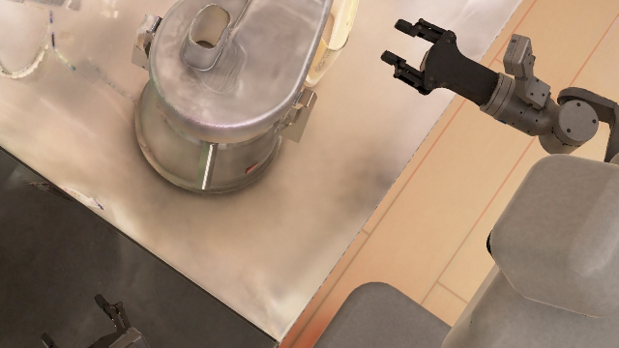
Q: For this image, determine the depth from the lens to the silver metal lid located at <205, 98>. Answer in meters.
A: about 2.3 meters
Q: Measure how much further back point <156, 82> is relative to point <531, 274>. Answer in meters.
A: about 0.4 meters
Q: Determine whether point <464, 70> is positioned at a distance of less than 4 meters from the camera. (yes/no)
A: yes
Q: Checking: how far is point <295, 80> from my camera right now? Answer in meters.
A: about 2.3 meters
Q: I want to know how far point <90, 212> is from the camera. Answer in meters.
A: about 2.5 meters
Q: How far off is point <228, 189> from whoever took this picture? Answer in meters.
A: about 2.5 meters
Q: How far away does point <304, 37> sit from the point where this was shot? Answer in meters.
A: about 2.3 meters
